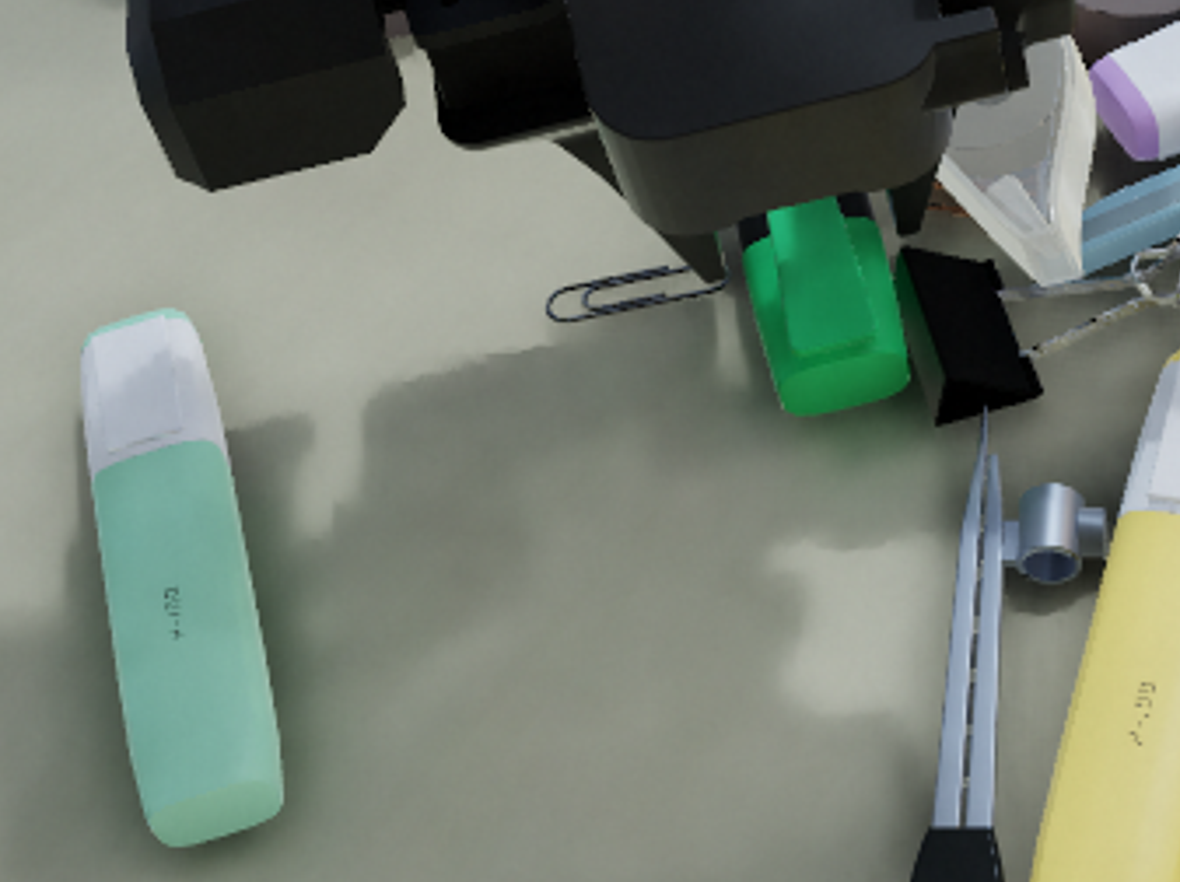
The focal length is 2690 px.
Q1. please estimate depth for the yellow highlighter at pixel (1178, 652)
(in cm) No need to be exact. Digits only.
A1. 41

